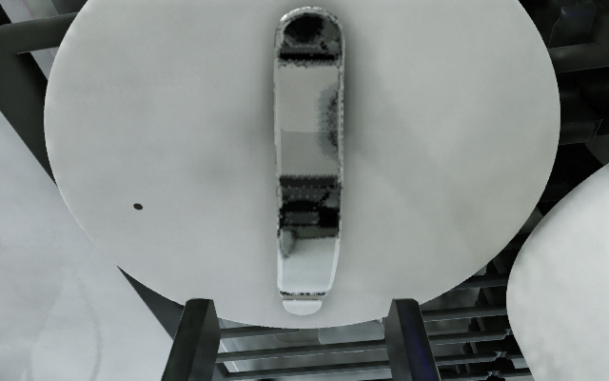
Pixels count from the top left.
Which is at a greater distance from the camera, the surface at (x=42, y=300) or the surface at (x=157, y=353)?
Answer: the surface at (x=157, y=353)
Which is at a greater distance from the camera, the surface at (x=258, y=170) or the surface at (x=463, y=367)?
Answer: the surface at (x=463, y=367)
Which is at a greater distance from the camera, the surface at (x=63, y=0) or the surface at (x=80, y=329)?
Answer: the surface at (x=80, y=329)
How far does the surface at (x=339, y=348) lie from the point of view of this shot in millimetres? Don't use digits.
Answer: two hundred seventy-five millimetres
